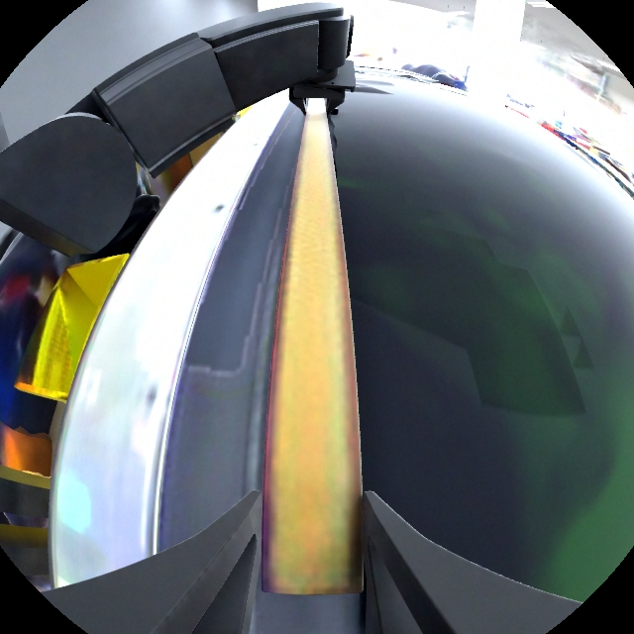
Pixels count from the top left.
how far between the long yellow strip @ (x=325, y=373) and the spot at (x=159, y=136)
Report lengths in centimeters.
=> About 17.6 centimeters.
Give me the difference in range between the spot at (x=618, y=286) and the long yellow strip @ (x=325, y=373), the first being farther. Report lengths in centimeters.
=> About 9.5 centimeters.
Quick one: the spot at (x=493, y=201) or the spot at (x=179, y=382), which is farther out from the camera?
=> The spot at (x=493, y=201).
